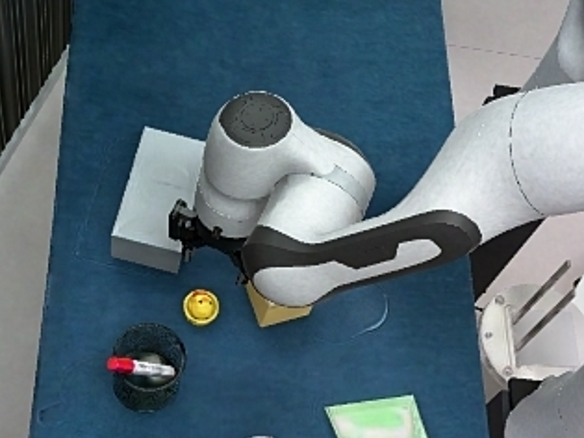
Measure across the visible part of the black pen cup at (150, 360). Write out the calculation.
True size: about 11.5 cm
Endpoints: (150, 322), (150, 411)
Apparent size = 411 - 322 = 89 px
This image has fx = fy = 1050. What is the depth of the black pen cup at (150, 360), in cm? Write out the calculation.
Depth = focal length * true size / apparent size = 1050 * 11.5 / 89 = 135.7 cm
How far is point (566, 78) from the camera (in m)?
1.46
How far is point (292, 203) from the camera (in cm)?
102.6
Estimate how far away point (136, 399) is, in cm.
131.1
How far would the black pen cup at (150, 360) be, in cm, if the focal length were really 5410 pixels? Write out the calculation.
Depth = focal length * true size / apparent size = 5410 * 11.5 / 89 = 699.0 cm
